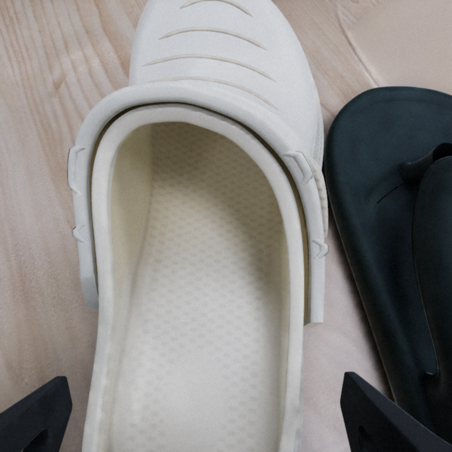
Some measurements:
Prompt: What's the image-vertical offset of the surface at (178, 35) from the gripper's line in the wrist camera? Round it.
Response: 12 cm up

Prompt: In the wrist camera image, what side-to-side and up-down translation aligns the tool tip with the surface at (193, 215)? Round it.
Response: 1 cm left and 3 cm up

Prompt: What's the left-right separation from the fingertips to the surface at (271, 123)? Round it.
Response: 2 cm right

Prompt: Along the approach axis only, how far from the fingertips to the surface at (178, 35)? Round it.
Response: about 9 cm

